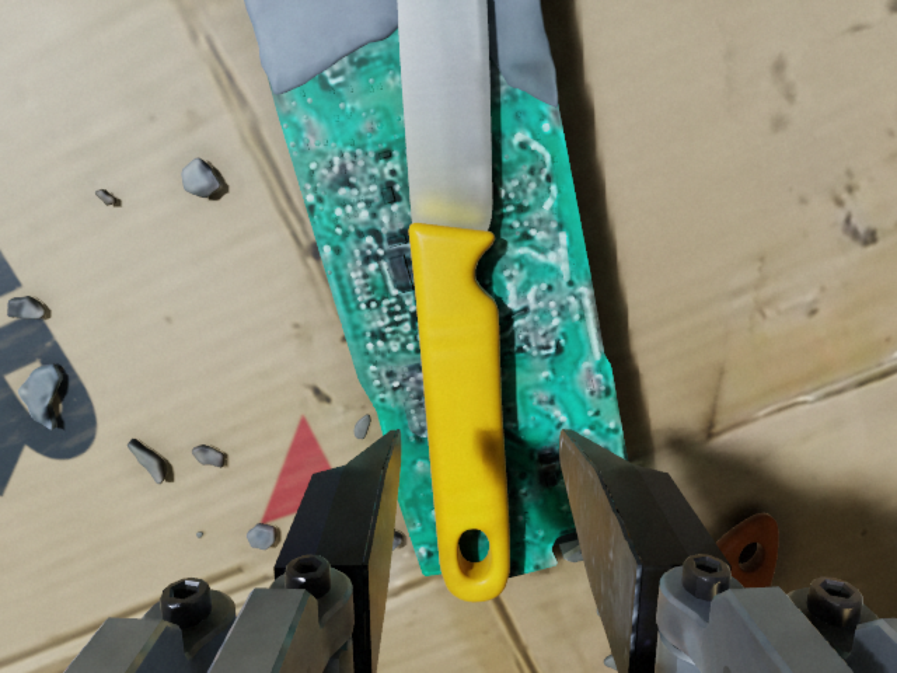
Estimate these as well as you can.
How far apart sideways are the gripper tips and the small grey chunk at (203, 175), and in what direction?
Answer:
0.079 m left
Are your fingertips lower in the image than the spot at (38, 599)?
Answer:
No
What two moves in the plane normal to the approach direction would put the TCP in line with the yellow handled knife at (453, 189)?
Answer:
0.006 m left, 0.051 m up
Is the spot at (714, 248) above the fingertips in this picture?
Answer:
Yes
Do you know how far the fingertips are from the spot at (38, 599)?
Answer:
Approx. 0.193 m
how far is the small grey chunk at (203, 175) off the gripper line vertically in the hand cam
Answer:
0.053 m up
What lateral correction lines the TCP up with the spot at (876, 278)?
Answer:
0.128 m right
